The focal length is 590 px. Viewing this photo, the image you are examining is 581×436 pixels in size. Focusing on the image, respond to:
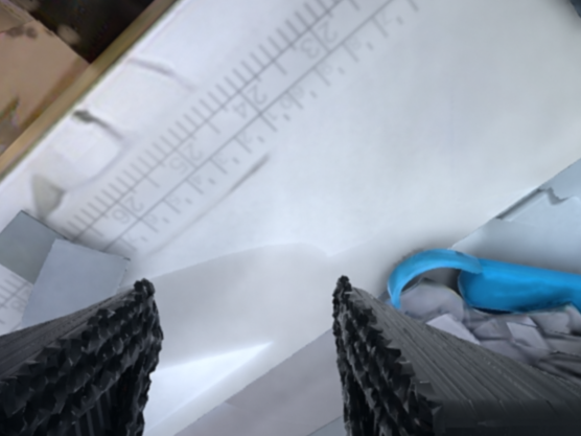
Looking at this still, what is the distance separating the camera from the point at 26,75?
0.351 meters

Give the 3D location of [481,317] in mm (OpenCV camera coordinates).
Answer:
(66, 34, 205)

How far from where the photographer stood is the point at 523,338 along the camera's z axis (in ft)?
0.669

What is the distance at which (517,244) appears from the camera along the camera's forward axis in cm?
20.7

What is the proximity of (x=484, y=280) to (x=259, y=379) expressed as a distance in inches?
3.67

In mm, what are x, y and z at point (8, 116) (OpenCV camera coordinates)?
(-175, -63, 363)

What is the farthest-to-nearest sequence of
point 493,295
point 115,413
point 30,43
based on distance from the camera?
point 30,43
point 493,295
point 115,413

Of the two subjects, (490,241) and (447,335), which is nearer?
(447,335)

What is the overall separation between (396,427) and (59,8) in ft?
0.692

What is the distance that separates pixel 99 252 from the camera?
185 millimetres

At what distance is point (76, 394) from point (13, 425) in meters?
0.020

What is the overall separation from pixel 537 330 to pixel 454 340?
131 millimetres

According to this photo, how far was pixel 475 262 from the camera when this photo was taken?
202mm

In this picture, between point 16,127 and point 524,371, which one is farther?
point 16,127

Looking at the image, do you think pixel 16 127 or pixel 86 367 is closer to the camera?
pixel 86 367

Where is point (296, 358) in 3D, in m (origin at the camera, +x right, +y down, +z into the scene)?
(0.002, 0.054, 0.227)

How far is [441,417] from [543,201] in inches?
6.09

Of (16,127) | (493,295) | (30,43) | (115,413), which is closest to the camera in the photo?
(115,413)

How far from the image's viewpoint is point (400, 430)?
7.4 cm

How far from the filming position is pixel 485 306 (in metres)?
0.207

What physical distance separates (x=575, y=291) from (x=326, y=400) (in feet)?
0.342

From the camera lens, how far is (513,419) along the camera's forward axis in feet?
0.203

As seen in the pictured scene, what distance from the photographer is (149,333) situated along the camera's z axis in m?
0.131
